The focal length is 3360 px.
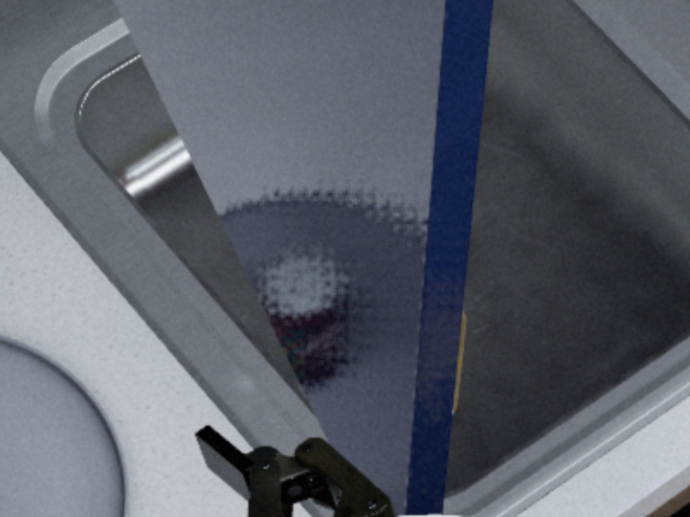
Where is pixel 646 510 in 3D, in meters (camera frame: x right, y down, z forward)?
(0.204, 0.171, 2.272)

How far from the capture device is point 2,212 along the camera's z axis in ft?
7.716

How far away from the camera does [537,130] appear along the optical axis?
100.11 inches

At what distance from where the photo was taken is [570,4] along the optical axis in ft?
8.065

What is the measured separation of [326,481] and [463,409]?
1.058 meters

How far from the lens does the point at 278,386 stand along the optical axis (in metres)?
2.289

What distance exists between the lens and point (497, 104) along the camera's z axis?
2.556 m

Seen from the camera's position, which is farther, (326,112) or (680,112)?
(680,112)

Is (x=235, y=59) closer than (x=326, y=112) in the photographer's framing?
No

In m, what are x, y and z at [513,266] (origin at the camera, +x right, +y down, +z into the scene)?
(0.125, 0.006, 2.486)

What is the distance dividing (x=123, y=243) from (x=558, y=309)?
34.0cm

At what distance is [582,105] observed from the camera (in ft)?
8.266

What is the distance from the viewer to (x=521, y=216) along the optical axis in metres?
2.508

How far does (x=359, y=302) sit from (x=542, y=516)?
2.655 feet

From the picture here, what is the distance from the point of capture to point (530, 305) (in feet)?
8.098

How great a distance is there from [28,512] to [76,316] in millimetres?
154

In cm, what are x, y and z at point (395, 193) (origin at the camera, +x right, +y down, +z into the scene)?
(2.0, -2.6, 132.9)

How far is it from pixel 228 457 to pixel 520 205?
1.142m

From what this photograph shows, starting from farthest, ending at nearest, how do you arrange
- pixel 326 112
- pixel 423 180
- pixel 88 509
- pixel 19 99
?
1. pixel 19 99
2. pixel 88 509
3. pixel 326 112
4. pixel 423 180

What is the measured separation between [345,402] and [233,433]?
72.1cm

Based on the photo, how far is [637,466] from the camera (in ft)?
7.413

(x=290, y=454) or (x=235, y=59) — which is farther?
(x=290, y=454)

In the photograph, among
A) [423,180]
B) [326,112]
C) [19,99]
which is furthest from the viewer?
[19,99]
